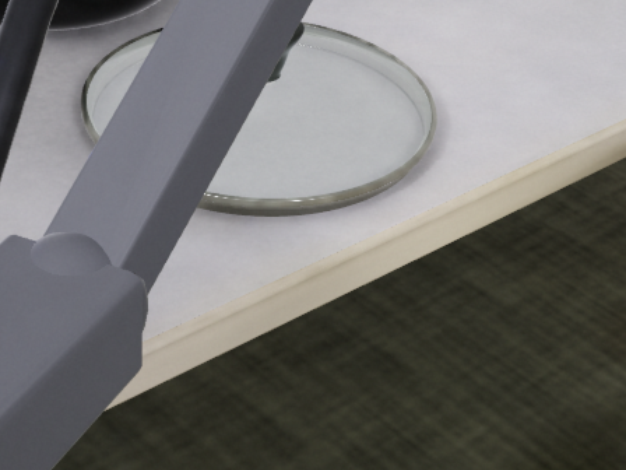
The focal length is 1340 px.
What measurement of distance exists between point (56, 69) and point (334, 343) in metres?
0.553

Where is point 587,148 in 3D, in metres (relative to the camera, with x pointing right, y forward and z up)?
(0.186, 0.904, 0.058)

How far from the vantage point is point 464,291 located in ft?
4.857

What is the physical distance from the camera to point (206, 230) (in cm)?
79.3

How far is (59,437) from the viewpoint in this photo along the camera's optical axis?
195mm

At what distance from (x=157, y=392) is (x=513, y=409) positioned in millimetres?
356

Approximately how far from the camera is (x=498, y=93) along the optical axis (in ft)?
3.112

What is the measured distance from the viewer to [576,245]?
156.6cm

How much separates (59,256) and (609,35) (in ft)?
2.890

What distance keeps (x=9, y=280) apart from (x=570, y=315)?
130.1 centimetres

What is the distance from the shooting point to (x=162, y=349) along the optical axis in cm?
71.1

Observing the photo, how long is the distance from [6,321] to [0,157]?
56mm

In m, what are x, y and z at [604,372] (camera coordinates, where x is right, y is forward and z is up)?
(0.304, 1.386, -0.144)

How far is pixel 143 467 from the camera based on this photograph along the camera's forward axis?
1234mm

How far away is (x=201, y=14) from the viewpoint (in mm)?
222

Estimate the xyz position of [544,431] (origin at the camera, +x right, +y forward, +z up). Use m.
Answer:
(0.228, 1.308, -0.194)

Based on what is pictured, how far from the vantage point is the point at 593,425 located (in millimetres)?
1319
